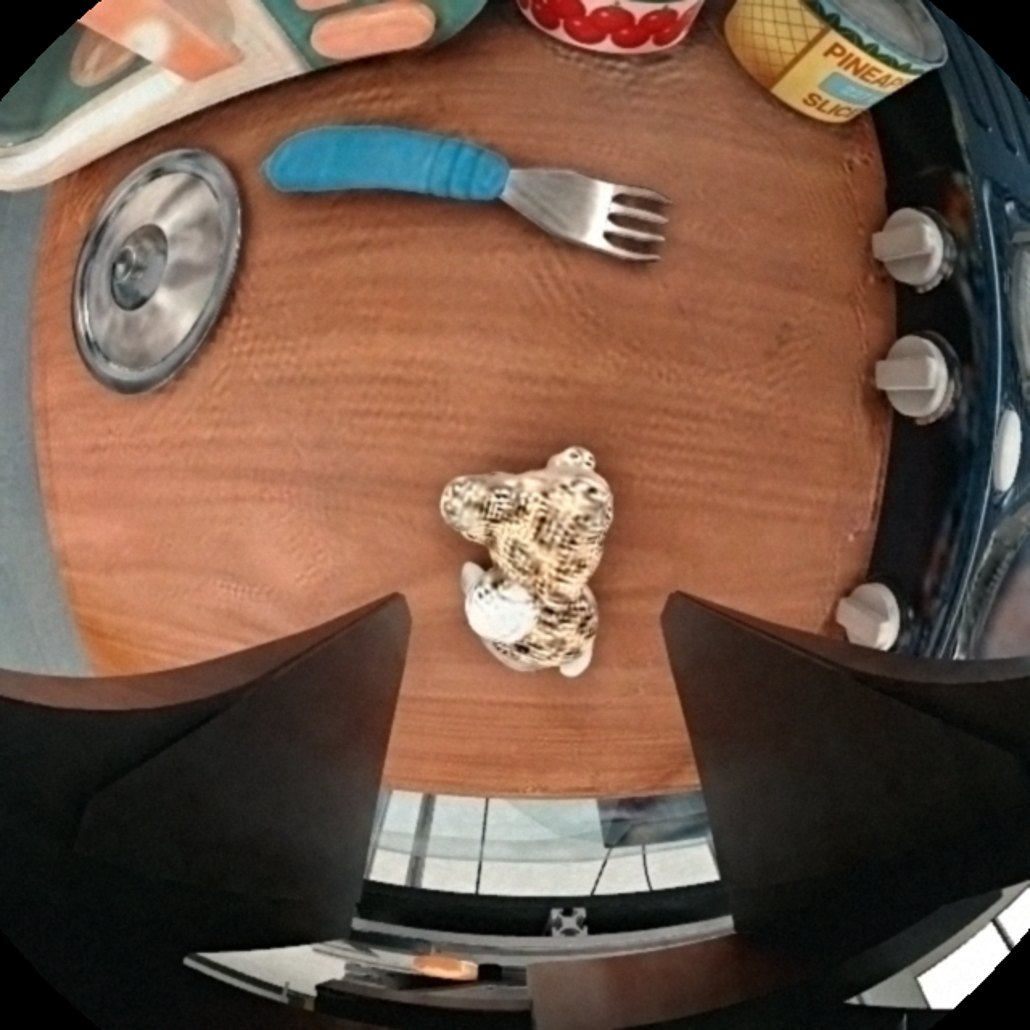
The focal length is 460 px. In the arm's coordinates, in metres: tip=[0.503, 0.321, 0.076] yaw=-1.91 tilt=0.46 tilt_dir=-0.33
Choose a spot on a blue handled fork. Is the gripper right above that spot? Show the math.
Blue handled fork: pixel (565, 208)
Where the gripper would land: (536, 589)
Offset right in the image ≈ 0.009 m
Offset up in the image ≈ 0.106 m
Image right, in the arm's axes = (cos(yaw), sin(yaw)) = (cos(-1.91), sin(-1.91)) = (-0.333, -0.943)
Image up, in the arm's axes = (-sin(yaw), cos(yaw)) = (0.943, -0.333)
Move = offset right × image right + offset up × image up = 0.009 × (-0.333, -0.943) + 0.106 × (0.943, -0.333) = (0.097, -0.044) m
New position = tip + move = (0.503, 0.321) + (0.097, -0.044) = (0.600, 0.277) m
Length of the move = √(0.097² + (-0.044)²) = 0.107 m
Lined up (within 0.02 m)? 0.107 ≥ 0.02, so no
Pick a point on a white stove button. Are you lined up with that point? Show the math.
White stove button: pixel (1005, 469)
Where the gripper would land: (536, 589)
Offset right in the image ≈ 0.164 m
Offset up in the image ≈ 0.042 m
Image right, in the arm's axes = (cos(yaw), sin(yaw)) = (cos(-1.91), sin(-1.91)) = (-0.333, -0.943)
Image up, in the arm's axes = (-sin(yaw), cos(yaw)) = (0.943, -0.333)
Move = offset right × image right + offset up × image up = 0.164 × (-0.333, -0.943) + 0.042 × (0.943, -0.333) = (-0.015, -0.169) m
New position = tip + move = (0.503, 0.321) + (-0.015, -0.169) = (0.488, 0.152) m
Length of the move = √((-0.015)² + (-0.169)²) = 0.170 m
Lined up (within 0.02 m)? 0.170 ≥ 0.02, so no
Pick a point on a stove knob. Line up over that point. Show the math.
Stove knob: pixel (906, 255)
Where the gripper would land: (536, 589)
Offset right in the image ≈ 0.128 m
Offset up in the image ≈ 0.110 m
Image right, in the arm's axes = (cos(yaw), sin(yaw)) = (cos(-1.91), sin(-1.91)) = (-0.333, -0.943)
Image up, in the arm's axes = (-sin(yaw), cos(yaw)) = (0.943, -0.333)
Move = offset right × image right + offset up × image up = 0.128 × (-0.333, -0.943) + 0.110 × (0.943, -0.333) = (0.061, -0.157) m
New position = tip + move = (0.503, 0.321) + (0.061, -0.157) = (0.564, 0.164) m
Length of the move = √(0.061² + (-0.157)²) = 0.168 m
Lined up before moving (within 0.02 m)? 0.168 ≥ 0.02, so no
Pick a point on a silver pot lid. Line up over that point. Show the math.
Silver pot lid: pixel (148, 333)
Where the gripper would land: (536, 589)
Offset right in the image ≈ -0.141 m
Offset up in the image ≈ 0.081 m
Image right, in the arm's axes = (cos(yaw), sin(yaw)) = (cos(-1.91), sin(-1.91)) = (-0.333, -0.943)
Image up, in the arm's axes = (-sin(yaw), cos(yaw)) = (0.943, -0.333)
Move = offset right × image right + offset up × image up = -0.141 × (-0.333, -0.943) + 0.081 × (0.943, -0.333) = (0.123, 0.106) m
New position = tip + move = (0.503, 0.321) + (0.123, 0.106) = (0.626, 0.427) m
Length of the move = √(0.123² + 0.106²) = 0.162 m
Lined up before moving (within 0.02 m)? 0.162 ≥ 0.02, so no
